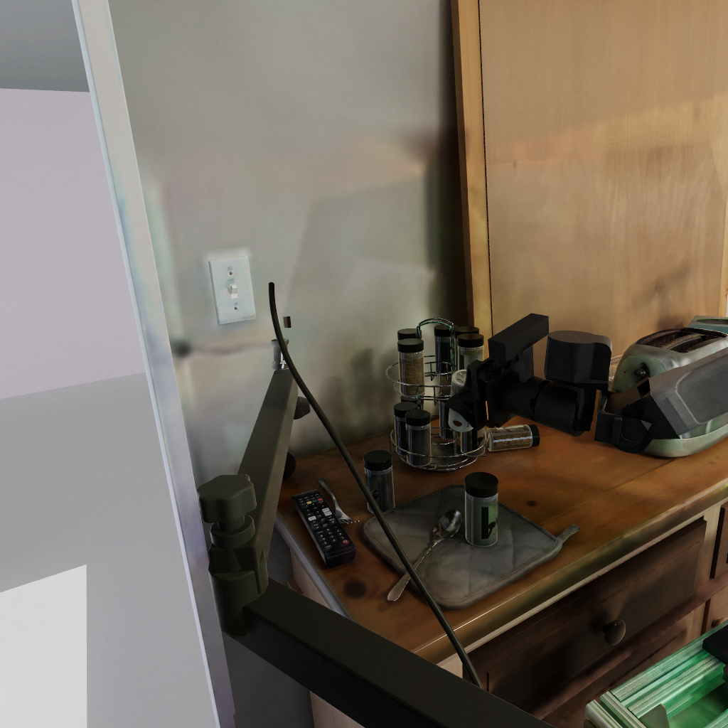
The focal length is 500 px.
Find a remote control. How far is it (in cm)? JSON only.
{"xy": [340, 545], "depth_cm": 66.9}
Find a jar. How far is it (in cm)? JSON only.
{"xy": [475, 517], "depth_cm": 65.6}
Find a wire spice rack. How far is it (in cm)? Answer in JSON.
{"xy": [443, 453], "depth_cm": 92.8}
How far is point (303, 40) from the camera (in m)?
0.794
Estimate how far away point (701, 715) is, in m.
0.577
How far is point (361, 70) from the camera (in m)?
0.850
